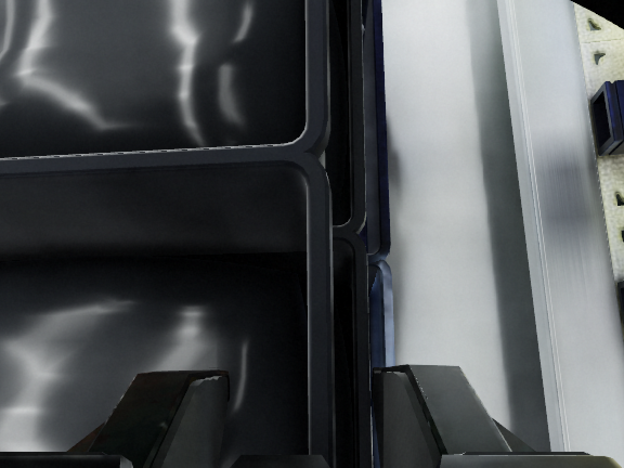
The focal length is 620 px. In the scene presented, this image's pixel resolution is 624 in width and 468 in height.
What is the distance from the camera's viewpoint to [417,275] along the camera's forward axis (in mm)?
273

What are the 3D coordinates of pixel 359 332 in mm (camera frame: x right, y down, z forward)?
(11, 23, 147)

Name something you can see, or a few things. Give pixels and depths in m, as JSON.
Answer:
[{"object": "metal rail", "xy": [581, 416], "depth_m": 0.197}]

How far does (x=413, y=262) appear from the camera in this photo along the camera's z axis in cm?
27.5

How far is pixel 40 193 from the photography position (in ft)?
0.354

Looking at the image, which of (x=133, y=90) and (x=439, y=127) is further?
(x=439, y=127)

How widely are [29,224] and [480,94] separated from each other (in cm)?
21.8

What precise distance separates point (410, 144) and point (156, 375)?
0.733 feet

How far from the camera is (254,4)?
138 mm

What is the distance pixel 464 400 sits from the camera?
0.072 meters

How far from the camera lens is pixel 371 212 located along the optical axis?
0.254 m

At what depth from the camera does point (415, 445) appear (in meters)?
0.069

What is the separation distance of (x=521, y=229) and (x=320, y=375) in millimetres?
206

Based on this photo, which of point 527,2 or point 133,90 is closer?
point 133,90

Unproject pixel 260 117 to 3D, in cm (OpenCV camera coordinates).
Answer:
(-1.2, -2.7, 14.1)

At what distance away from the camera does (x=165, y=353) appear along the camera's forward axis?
12.2cm

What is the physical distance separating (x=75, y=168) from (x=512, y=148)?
223 mm

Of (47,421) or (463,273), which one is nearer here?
(47,421)
